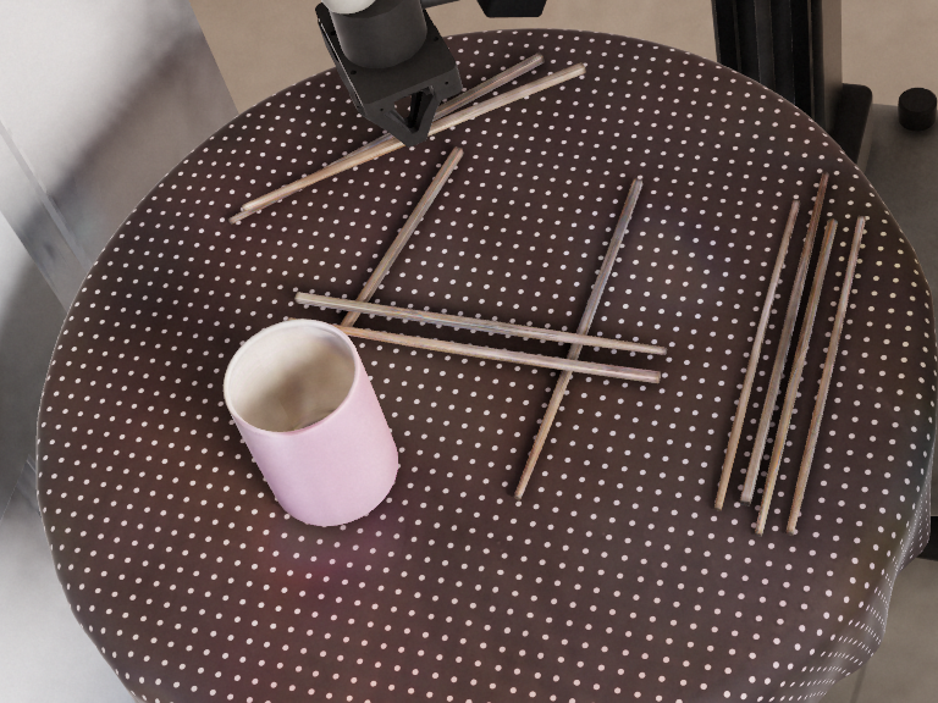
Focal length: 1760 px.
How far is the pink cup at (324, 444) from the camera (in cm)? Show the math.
Actual size ≈ 13.3 cm
Endpoints: (266, 327), (361, 517)
Size in pixels = √((361 − 266)² + (517 − 327)²) = 212 px
Depth = focal length × actual size / size in pixels = 1760 × 13.3 / 212 = 110.4 cm
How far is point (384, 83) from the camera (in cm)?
111.6
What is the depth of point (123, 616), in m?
1.083
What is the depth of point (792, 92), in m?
1.669
